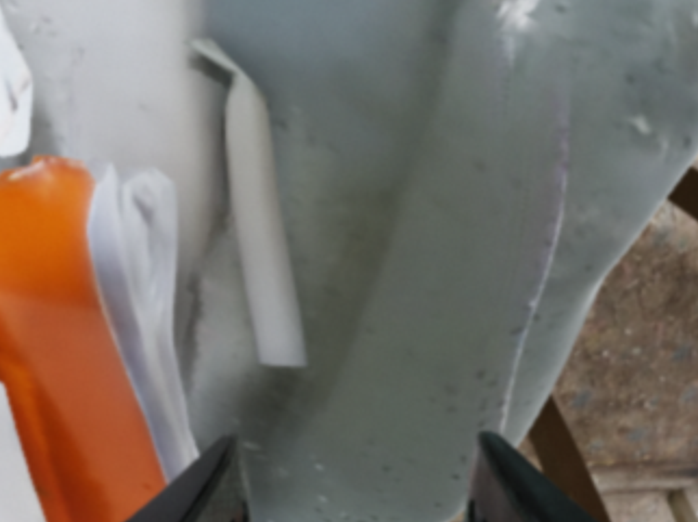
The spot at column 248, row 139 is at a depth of 18.5 cm.
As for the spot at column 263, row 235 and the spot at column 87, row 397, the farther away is the spot at column 263, row 235.
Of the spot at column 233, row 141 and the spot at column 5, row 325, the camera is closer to the spot at column 5, row 325.
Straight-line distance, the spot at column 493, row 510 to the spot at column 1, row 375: 16.2 cm.
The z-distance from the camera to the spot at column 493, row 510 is 7.3 cm.
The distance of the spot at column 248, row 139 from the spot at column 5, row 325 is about 10.3 cm.
